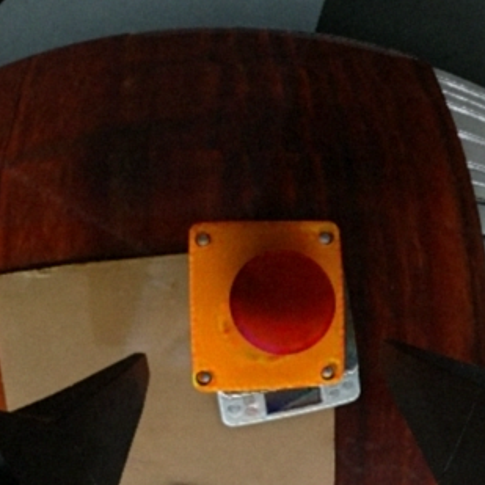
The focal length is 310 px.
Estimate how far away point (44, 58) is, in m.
0.238
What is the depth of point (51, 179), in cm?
23.1
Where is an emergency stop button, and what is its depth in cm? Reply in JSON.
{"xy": [291, 286], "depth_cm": 10.4}
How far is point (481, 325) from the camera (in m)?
0.234
